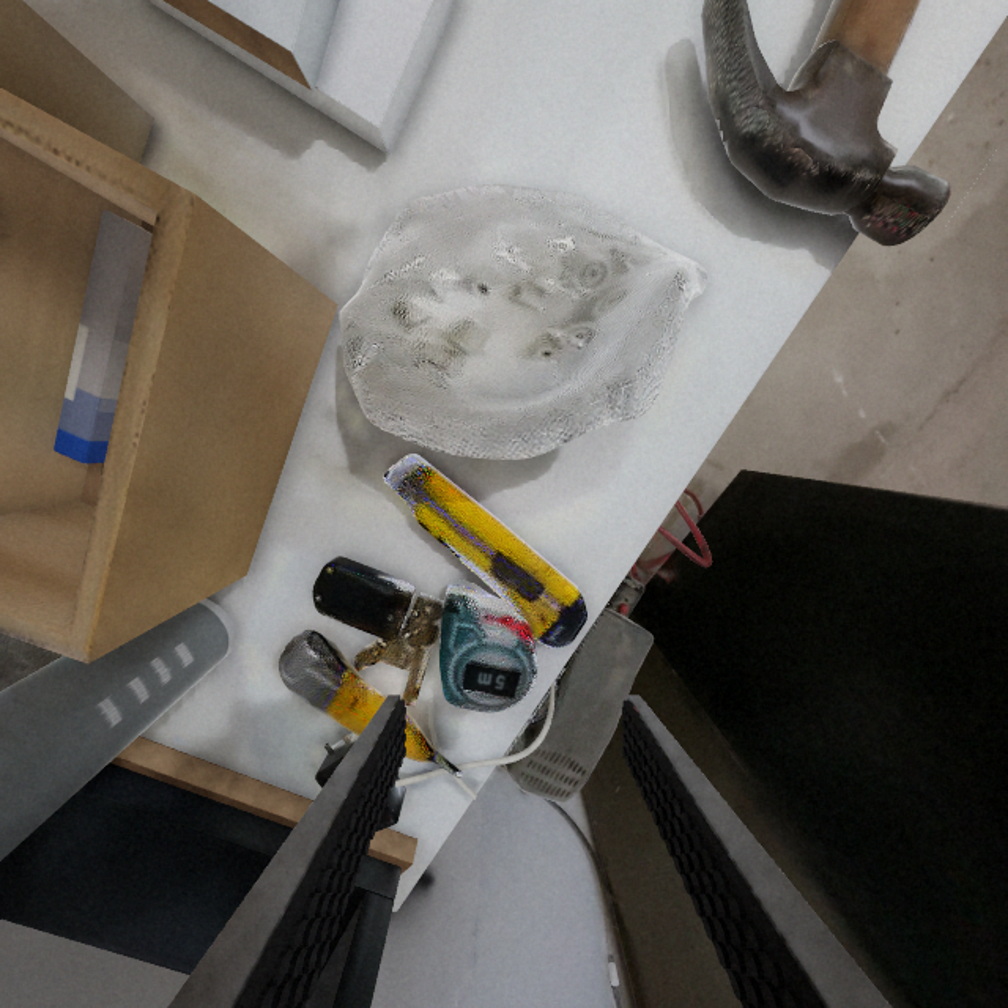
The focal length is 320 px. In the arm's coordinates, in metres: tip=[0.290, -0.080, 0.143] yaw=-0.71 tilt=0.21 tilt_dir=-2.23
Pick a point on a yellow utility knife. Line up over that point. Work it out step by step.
Yellow utility knife: at (455, 511)
Going straight down, the gripper lands at: (509, 628)
Gap right in the picture ≈ -0.030 m
Gap up in the picture ≈ 0.064 m
Picture right, in the arm's axes = (cos(yaw), sin(yaw)) = (cos(-0.71), sin(-0.71)) = (0.758, -0.652)
Picture up, in the arm's axes = (-sin(yaw), cos(yaw)) = (0.652, 0.758)
Move = gap right * picture right + gap up * picture up = -0.030 * (0.758, -0.652) + 0.064 * (0.652, 0.758) = (0.019, 0.068) m
Target = tip + move = (0.290, -0.080) + (0.019, 0.068) = (0.309, -0.012) m
Length of the move = sqrt(0.019^2 + 0.068^2) = 0.071 m
Lined up already (within 0.02 m)? 0.071 >= 0.02, so no
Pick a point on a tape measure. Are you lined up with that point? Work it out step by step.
Tape measure: at (489, 671)
Going straight down, the gripper lands at: (509, 628)
Gap right in the picture ≈ -0.011 m
Gap up in the picture ≈ -0.027 m
Picture right, in the arm's axes = (cos(yaw), sin(yaw)) = (cos(-0.71), sin(-0.71)) = (0.758, -0.652)
Picture up, in the arm's axes = (-sin(yaw), cos(yaw)) = (0.652, 0.758)
Move = gap right * picture right + gap up * picture up = -0.011 * (0.758, -0.652) + (-0.027) * (0.652, 0.758) = (-0.026, -0.013) m
Target = tip + move = (0.290, -0.080) + (-0.026, -0.013) = (0.264, -0.093) m
Length of the move = sqrt((-0.026)^2 + (-0.013)^2) = 0.029 m
Lined up (within 0.02 m)? 0.029 >= 0.02, so no
